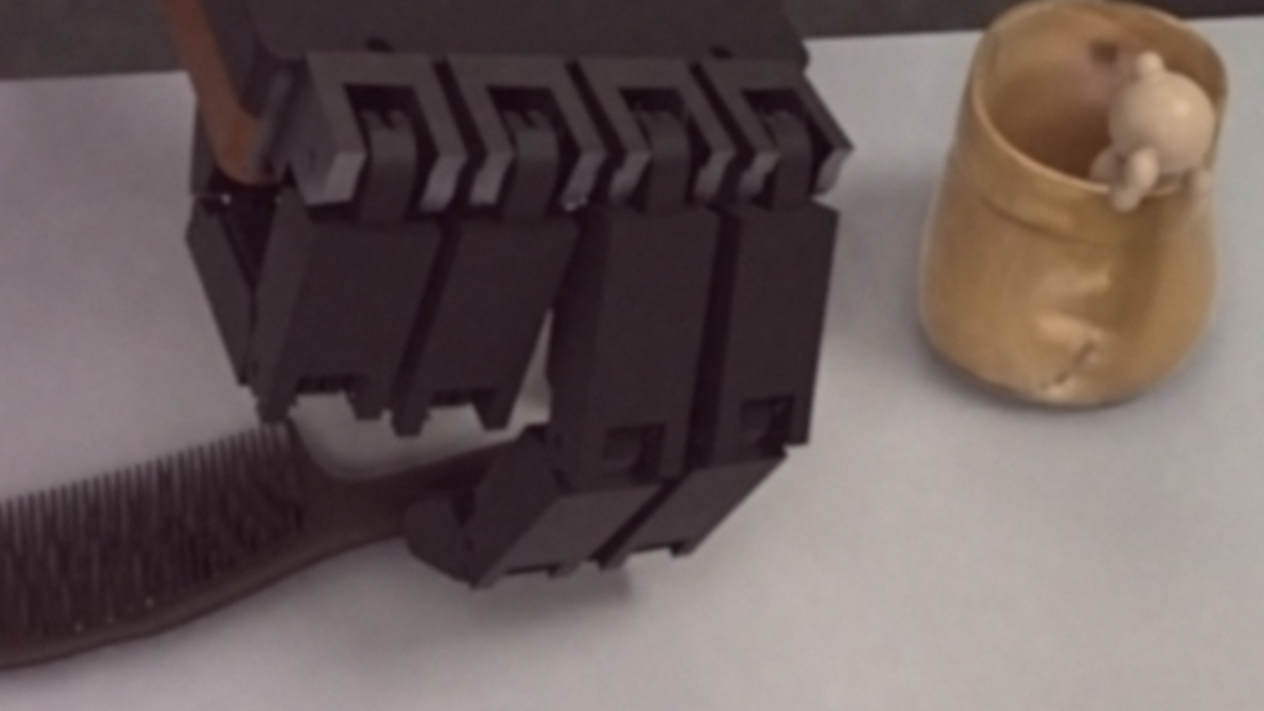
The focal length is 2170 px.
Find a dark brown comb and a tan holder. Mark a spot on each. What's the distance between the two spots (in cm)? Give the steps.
Dark brown comb: pixel (337, 531), depth ≈ 52.1 cm
Tan holder: pixel (1043, 222), depth ≈ 54.2 cm
Gap in the image plane ≈ 18.7 cm
Depth gap = 54.2 − 52.1 = 2.1 cm
Total distance = √(gap in the image plane² + depth gap²) = √(18.7² + 2.1²) = 18.8 cm
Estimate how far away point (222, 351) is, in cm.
56.8
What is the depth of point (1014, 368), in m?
0.568
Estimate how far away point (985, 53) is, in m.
0.564
